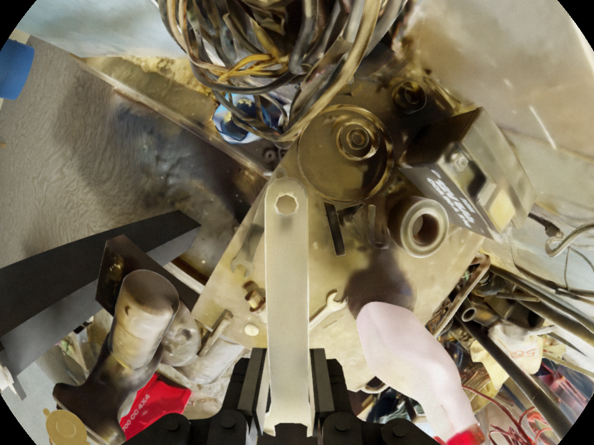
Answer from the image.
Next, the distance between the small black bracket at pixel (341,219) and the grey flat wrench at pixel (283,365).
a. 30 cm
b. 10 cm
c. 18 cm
c
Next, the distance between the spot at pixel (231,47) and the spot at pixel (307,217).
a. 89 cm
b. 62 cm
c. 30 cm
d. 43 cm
d
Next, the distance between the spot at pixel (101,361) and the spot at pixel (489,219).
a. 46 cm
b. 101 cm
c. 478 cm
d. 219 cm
a
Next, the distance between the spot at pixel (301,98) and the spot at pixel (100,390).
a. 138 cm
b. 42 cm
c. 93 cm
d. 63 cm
b
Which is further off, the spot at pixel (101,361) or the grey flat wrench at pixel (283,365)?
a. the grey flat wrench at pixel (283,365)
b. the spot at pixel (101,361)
b
